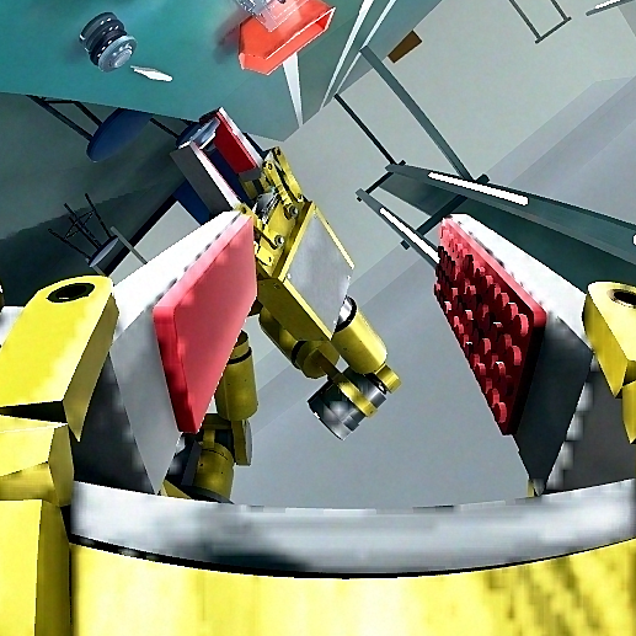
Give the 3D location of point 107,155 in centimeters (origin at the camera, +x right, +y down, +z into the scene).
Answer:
(-78.1, -58.6, 136.9)

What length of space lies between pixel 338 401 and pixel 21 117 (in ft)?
5.73

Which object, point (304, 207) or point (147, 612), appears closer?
point (147, 612)

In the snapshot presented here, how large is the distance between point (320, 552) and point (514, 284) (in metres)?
0.05

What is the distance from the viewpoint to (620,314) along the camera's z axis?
0.04m

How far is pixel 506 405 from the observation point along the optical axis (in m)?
0.06

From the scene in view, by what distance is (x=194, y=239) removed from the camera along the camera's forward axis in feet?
0.27

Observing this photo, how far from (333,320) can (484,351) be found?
0.33m

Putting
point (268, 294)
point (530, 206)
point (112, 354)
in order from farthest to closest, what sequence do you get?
point (530, 206) > point (268, 294) > point (112, 354)

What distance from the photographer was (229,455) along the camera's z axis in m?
0.79

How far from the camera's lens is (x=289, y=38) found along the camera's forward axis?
48.2 centimetres

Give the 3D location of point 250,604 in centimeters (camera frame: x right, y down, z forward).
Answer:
(-0.4, 1.5, 1.9)

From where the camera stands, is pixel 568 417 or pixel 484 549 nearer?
pixel 484 549

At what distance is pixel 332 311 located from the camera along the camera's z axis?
401 millimetres

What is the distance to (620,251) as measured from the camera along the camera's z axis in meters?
0.85

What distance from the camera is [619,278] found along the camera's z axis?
0.89 m
